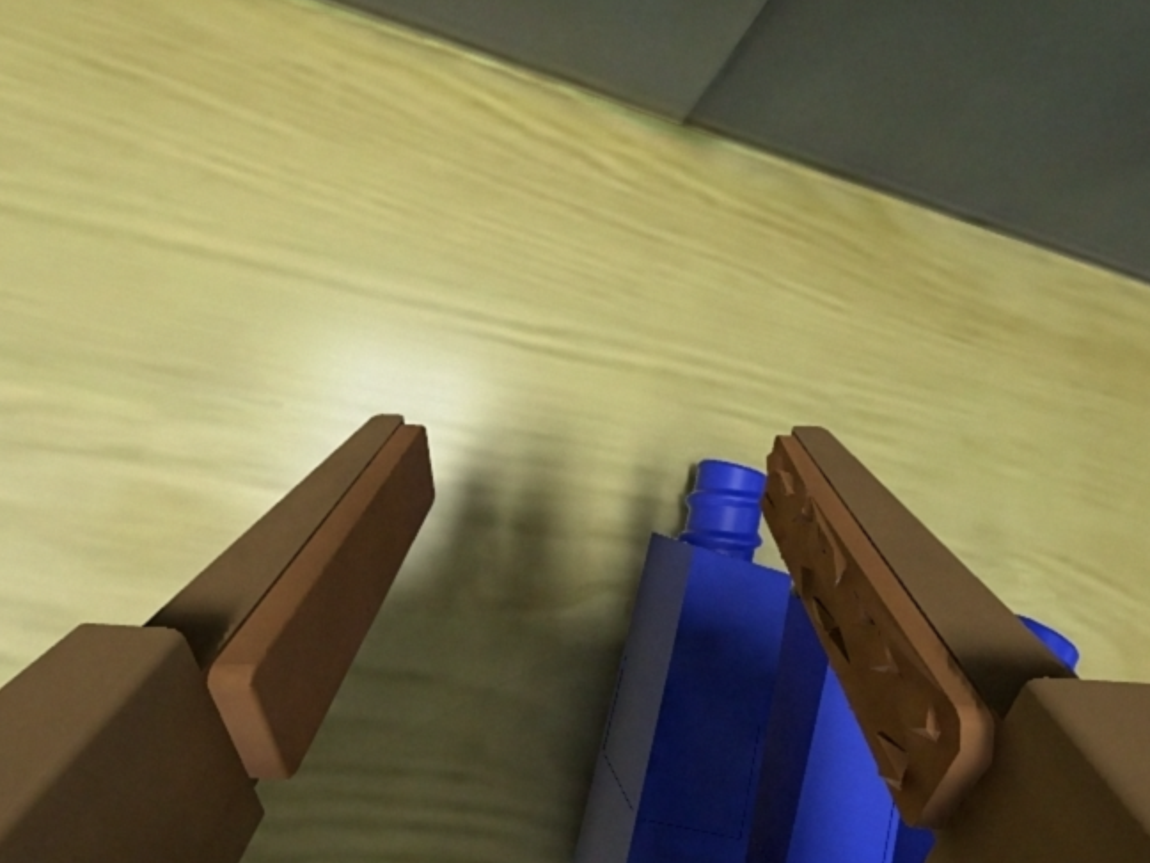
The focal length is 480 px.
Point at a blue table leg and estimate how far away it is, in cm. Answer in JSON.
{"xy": [664, 824], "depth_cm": 11.1}
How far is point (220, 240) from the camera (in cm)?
14.1
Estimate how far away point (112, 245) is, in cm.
13.5
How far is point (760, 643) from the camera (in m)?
0.124
